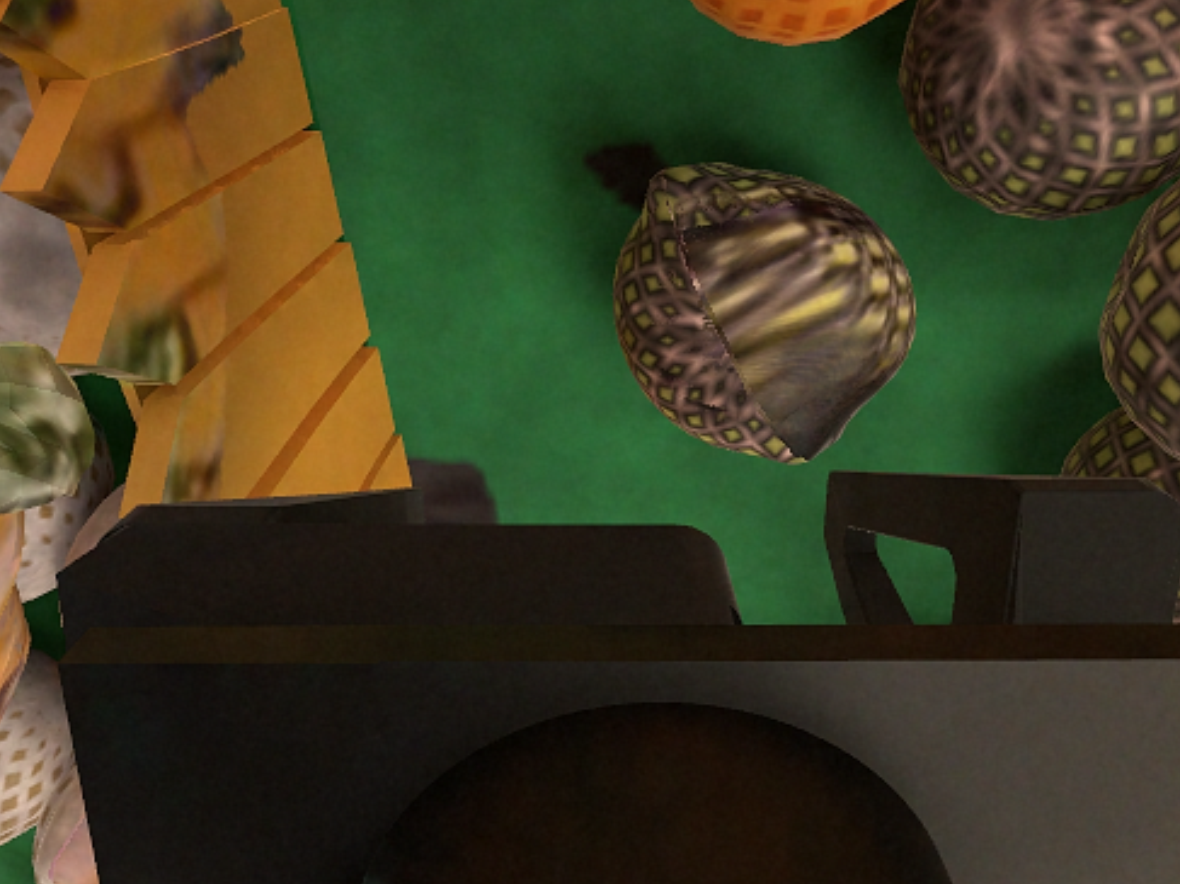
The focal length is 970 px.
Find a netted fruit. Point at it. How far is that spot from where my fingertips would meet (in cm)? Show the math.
Where the fingertips would meet: at (625, 512), depth: about 18.8 cm
Netted fruit: at (774, 272), depth: about 22.1 cm
Ahead = object depth - fingertip depth = 22.1 - 18.8 = 3.3 cm
Right of the fingertips: about 3.5 cm
Down from the fingertips: about -5.1 cm
Straight-line distance = sqrt(ahead^2 + right^2 + down^2) = sqrt(3.3^2 + 3.5^2 + (-5.1)^2) = 7.0 cm
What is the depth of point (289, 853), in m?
0.088
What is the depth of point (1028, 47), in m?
0.193
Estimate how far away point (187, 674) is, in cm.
8.2
